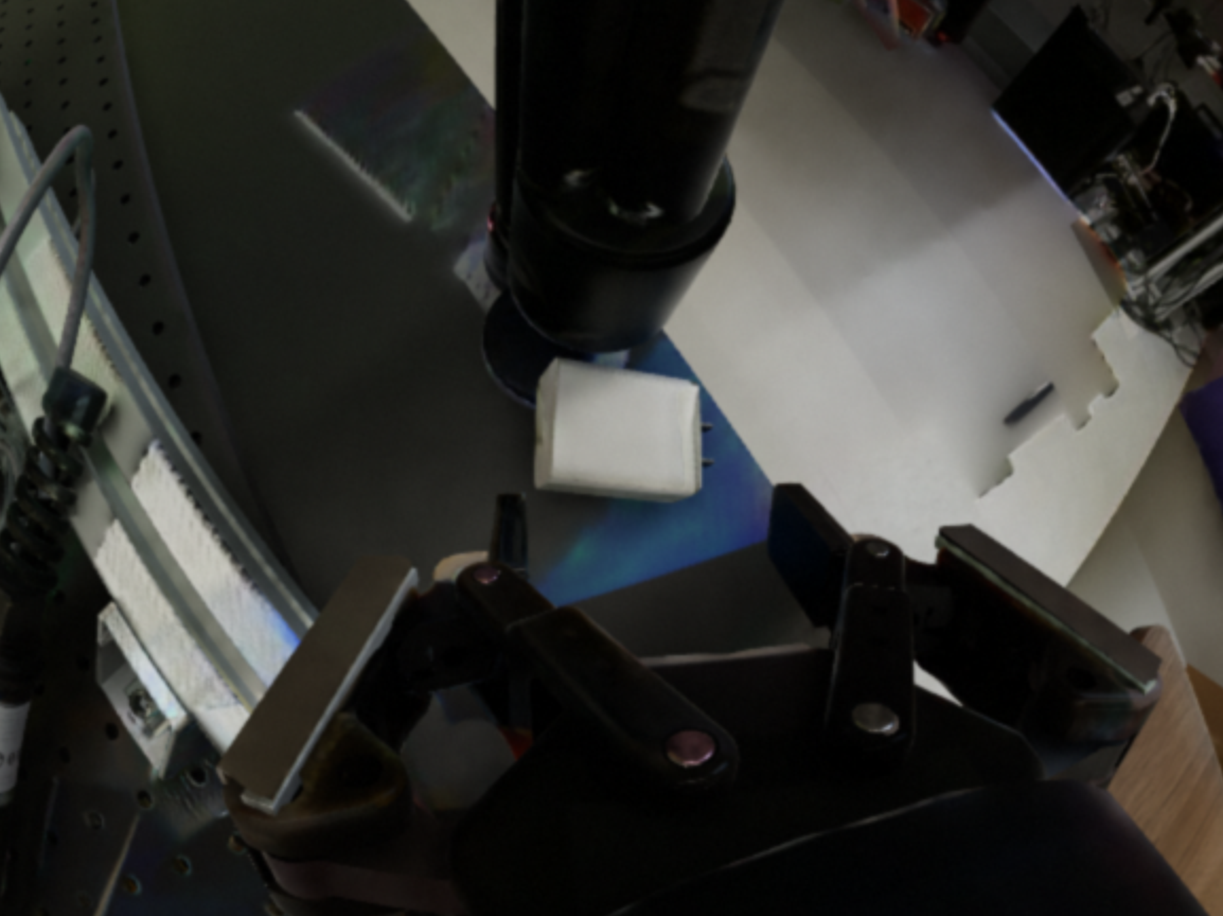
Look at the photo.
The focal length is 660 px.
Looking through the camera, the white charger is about 19.2 cm away.
